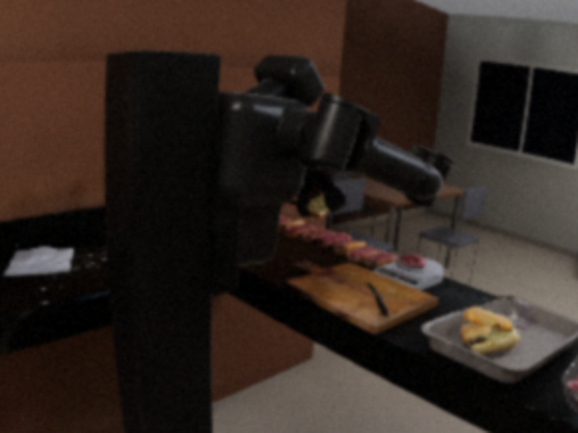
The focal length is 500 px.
(1) i need the depth for the white kitchen scale at (404,277)
Solution: Looks like 1.47 m.
(2) The brown wooden cutting board at (340,296) is how far from the camera?
Solution: 1.30 m, roughly.
(3) Which of these is closer to the viewer: the silver foil tray at (445,334) or the white cloth at (20,261)?
Solution: The silver foil tray.
(4) how far is the white cloth at (20,261) from the brown wooden cutting board at (340,296) in real life
Solution: I'd say 0.98 m.
(5) distance camera the spot at (249,96)
Solution: The spot at (249,96) sits about 0.95 m away.
